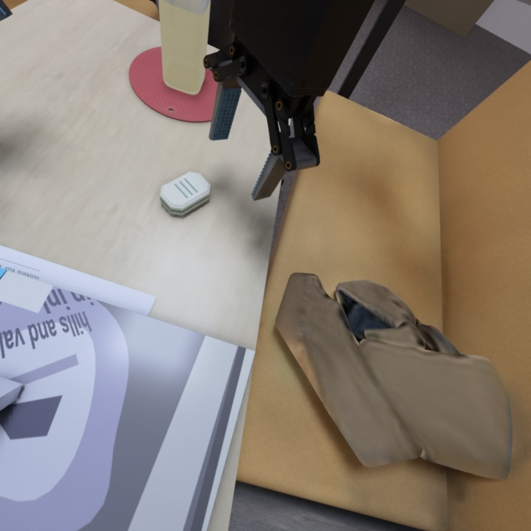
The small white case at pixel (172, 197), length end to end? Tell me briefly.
It comes to about 6.7 centimetres.
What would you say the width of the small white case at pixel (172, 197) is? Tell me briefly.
4.5 centimetres
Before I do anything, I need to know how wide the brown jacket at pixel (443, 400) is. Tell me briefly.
Best guess: 43.4 centimetres.
